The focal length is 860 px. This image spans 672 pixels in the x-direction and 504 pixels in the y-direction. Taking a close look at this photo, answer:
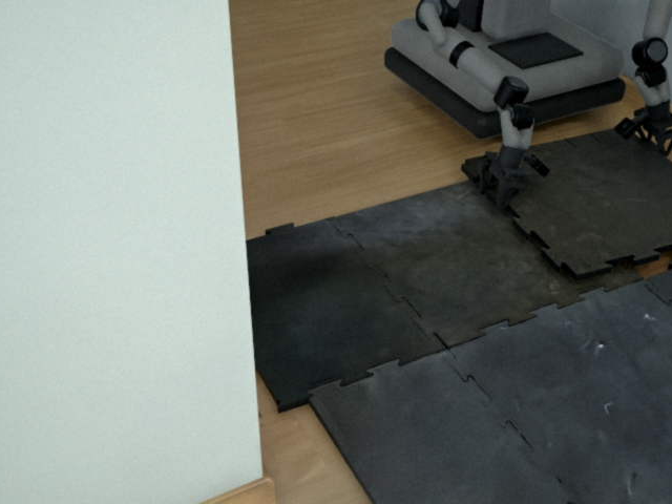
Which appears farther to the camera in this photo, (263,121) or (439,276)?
(263,121)

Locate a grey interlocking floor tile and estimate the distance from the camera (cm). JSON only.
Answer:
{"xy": [613, 357], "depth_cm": 159.8}

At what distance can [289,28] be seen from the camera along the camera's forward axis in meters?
2.84

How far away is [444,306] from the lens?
1710mm

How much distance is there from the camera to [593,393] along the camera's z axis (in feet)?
5.01

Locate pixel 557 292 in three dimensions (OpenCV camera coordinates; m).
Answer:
(0.447, 0.082, 1.745)

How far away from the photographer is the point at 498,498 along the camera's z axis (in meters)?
1.35

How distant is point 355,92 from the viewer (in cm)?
247.6

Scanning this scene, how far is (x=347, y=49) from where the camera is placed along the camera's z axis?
2709 millimetres

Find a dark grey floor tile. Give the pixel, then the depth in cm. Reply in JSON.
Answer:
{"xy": [306, 335], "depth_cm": 164.1}

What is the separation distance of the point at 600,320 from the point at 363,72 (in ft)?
3.94

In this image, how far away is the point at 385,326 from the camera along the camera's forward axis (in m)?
1.66

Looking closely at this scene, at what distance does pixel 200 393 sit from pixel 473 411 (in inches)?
21.46

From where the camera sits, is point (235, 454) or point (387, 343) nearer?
point (235, 454)

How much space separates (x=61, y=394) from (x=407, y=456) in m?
0.60

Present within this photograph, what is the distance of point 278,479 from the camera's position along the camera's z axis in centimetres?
139.6

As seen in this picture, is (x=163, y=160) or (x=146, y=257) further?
(x=146, y=257)

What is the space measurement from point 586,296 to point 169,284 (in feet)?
3.28

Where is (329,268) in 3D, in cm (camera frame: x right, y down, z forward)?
(-1.4, 3.4, 180.5)
